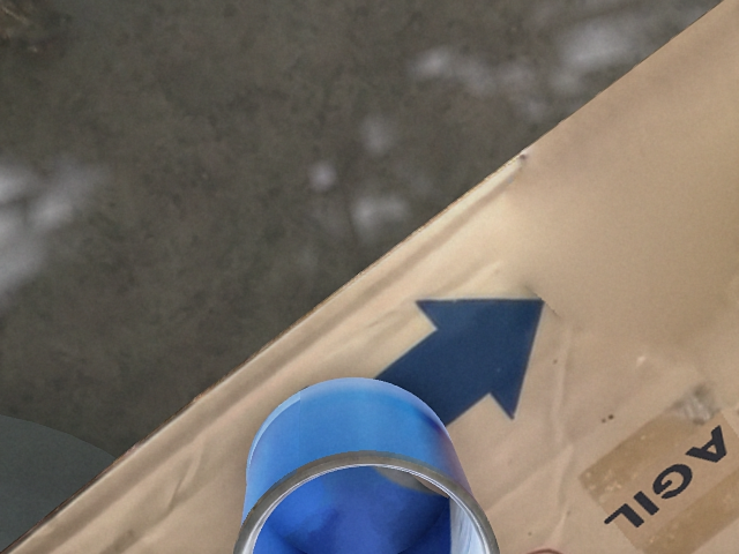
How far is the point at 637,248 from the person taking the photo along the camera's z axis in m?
0.267

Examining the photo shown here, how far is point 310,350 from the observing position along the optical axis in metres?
0.267

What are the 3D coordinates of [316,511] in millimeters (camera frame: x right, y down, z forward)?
(-17, 76, 279)

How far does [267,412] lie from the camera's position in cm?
27.1

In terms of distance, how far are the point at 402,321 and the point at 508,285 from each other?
3.5cm

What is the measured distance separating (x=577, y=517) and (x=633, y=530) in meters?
0.020

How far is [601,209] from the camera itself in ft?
0.863

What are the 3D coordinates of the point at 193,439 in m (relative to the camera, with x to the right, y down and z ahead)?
(-0.056, 0.051, 0.271)

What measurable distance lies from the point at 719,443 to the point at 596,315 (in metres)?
0.063

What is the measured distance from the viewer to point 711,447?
284 mm

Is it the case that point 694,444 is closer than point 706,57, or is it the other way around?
point 706,57

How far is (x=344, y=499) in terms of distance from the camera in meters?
0.279

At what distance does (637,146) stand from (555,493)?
0.378ft

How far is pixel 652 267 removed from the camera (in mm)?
268

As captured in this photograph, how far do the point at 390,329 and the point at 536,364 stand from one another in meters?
0.048

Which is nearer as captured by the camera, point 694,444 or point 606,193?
point 606,193

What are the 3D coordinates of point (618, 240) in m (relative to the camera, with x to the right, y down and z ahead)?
(0.077, -0.011, 0.266)

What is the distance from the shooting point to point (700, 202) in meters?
0.265

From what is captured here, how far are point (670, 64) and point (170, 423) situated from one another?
7.37 inches

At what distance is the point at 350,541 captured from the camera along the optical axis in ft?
0.926
